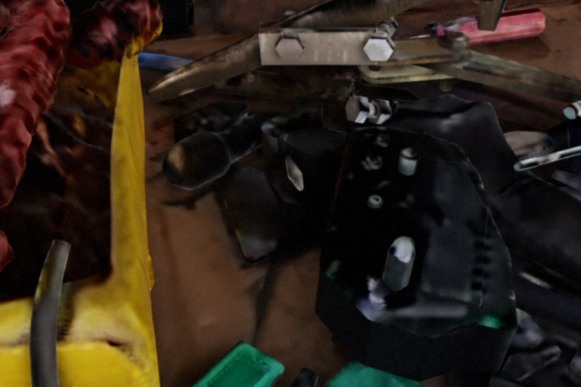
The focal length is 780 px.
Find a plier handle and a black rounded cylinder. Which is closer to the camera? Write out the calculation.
Plier handle: pixel (50, 290), depth ~ 24.9 cm
Black rounded cylinder: pixel (201, 150), depth ~ 41.3 cm
Comparison: 24.9 < 41.3
Answer: plier handle
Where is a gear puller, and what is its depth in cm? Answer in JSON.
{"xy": [334, 37], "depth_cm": 42.4}
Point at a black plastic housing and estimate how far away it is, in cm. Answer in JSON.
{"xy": [436, 257], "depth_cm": 31.2}
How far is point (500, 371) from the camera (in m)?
0.340
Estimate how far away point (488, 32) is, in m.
0.528
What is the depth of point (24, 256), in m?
0.298
